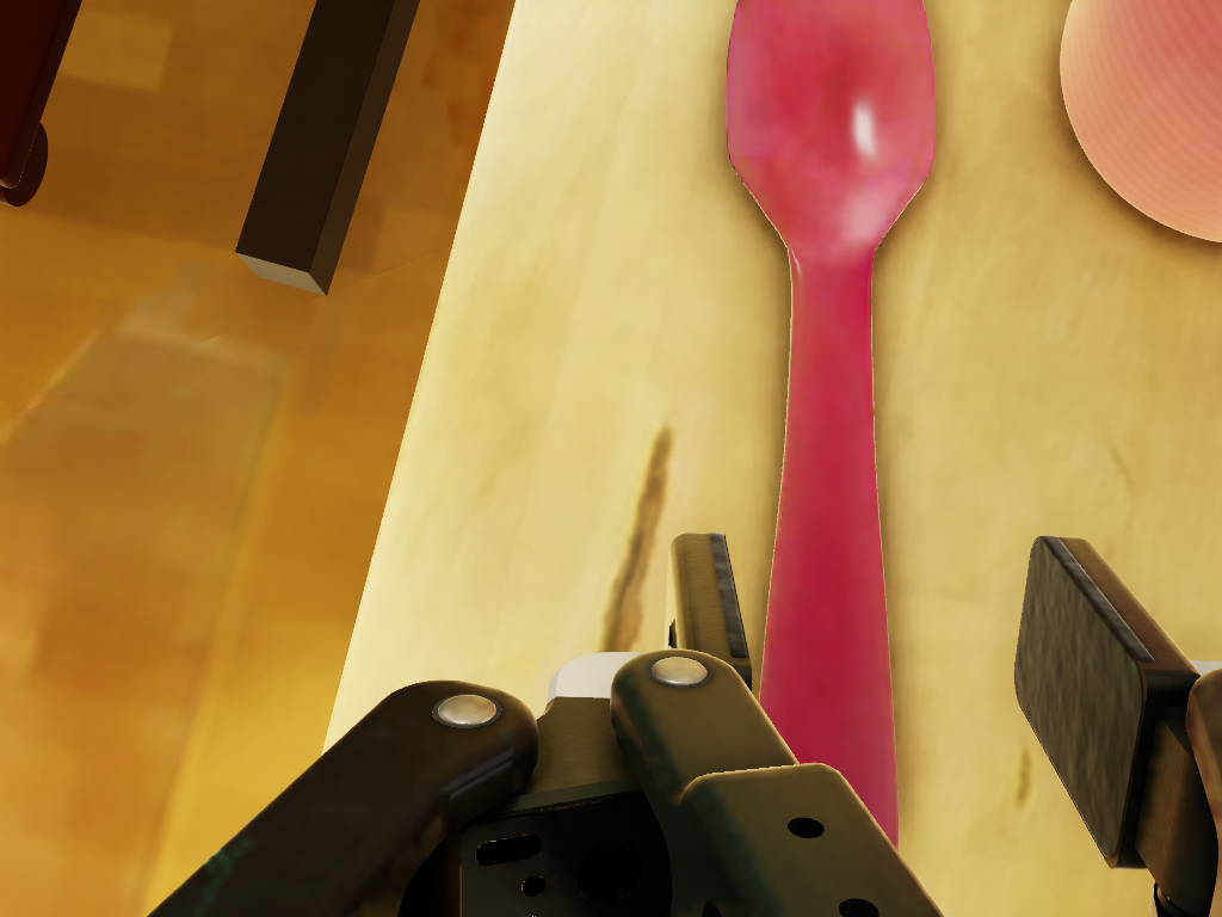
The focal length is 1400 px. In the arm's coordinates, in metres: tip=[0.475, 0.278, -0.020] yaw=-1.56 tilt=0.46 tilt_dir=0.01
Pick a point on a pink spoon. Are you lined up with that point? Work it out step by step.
Pink spoon: pixel (789, 108)
Where the gripper would land: (817, 609)
Gap right in the image ≈ -0.004 m
Gap up in the image ≈ 0.080 m
Image right, in the arm's axes = (cos(yaw), sin(yaw)) = (cos(-1.56), sin(-1.56)) = (0.011, -1.000)
Image up, in the arm's axes = (-sin(yaw), cos(yaw)) = (1.000, 0.011)
Move = gap right × image right + gap up × image up = -0.004 × (0.011, -1.000) + 0.080 × (1.000, 0.011) = (0.080, 0.005) m
Goal = tip + move = (0.475, 0.278) + (0.080, 0.005) = (0.555, 0.283) m
Length of the move = √(0.080² + 0.005²) = 0.080 m
Lined up (within 0.02 m)? 0.080 ≥ 0.02, so no
